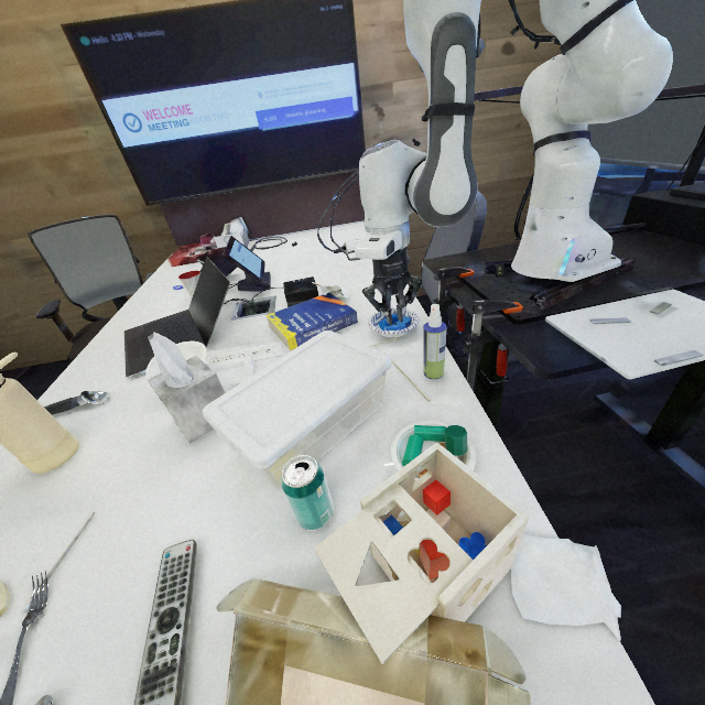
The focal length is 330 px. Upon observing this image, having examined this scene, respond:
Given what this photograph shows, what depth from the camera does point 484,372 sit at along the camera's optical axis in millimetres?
927

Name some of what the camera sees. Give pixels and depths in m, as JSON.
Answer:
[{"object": "tv remote control", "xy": [165, 655], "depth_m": 0.402}, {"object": "wooden shape sorter", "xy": [377, 620], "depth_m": 0.317}]

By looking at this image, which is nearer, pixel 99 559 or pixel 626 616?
pixel 99 559

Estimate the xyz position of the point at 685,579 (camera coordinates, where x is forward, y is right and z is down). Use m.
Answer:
(1.011, 1.036, 0.707)

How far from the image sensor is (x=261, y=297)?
1298 millimetres

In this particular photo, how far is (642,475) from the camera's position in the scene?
1.29 m

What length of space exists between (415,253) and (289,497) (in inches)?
93.96

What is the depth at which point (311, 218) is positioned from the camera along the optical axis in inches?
79.18

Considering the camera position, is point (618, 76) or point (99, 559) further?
point (99, 559)

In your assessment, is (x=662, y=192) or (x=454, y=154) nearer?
(x=454, y=154)

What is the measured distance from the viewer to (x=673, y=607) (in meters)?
0.96

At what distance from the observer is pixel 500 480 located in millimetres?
557

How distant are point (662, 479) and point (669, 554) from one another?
31.1 centimetres

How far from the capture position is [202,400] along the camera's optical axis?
69.4 cm

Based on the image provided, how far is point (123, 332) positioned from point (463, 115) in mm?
1240

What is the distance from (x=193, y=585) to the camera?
0.47 metres

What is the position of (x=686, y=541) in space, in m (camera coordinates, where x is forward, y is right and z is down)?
(1.093, 1.124, 0.635)

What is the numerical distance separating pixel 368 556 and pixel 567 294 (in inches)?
25.95
